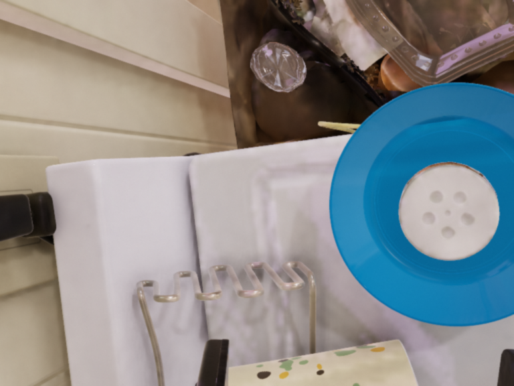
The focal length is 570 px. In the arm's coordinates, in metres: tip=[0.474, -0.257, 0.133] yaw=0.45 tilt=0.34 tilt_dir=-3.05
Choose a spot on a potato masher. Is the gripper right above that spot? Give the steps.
Potato masher: at (179, 275)
Where the gripper would land: (398, 264)
Error right in the image ≈ -0.128 m
Error up in the image ≈ -0.015 m
Image right, in the arm's axes = (cos(yaw), sin(yaw)) = (cos(0.45), sin(0.45)) = (0.900, 0.435)
Image up, in the arm's axes = (-sin(yaw), cos(yaw)) = (-0.435, 0.900)
Move = error right × image right + error up × image up = -0.128 × (0.900, 0.435) + (-0.015) × (-0.435, 0.900) = (-0.109, -0.069) m
Goal = tip + move = (0.474, -0.257) + (-0.109, -0.069) = (0.365, -0.326) m
Length of the move = √((-0.109)² + (-0.069)²) = 0.129 m
Lined up (within 0.02 m)? 0.129 ≥ 0.02, so no
